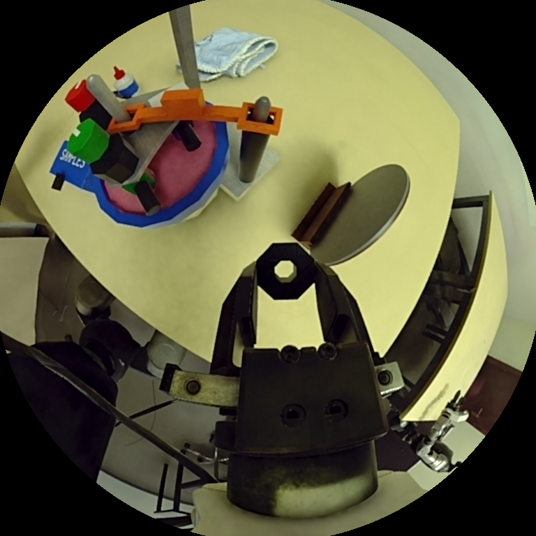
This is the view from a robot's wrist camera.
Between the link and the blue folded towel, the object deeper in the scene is the blue folded towel.
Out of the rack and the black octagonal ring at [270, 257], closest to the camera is the black octagonal ring.
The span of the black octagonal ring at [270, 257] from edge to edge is 3.4 cm.
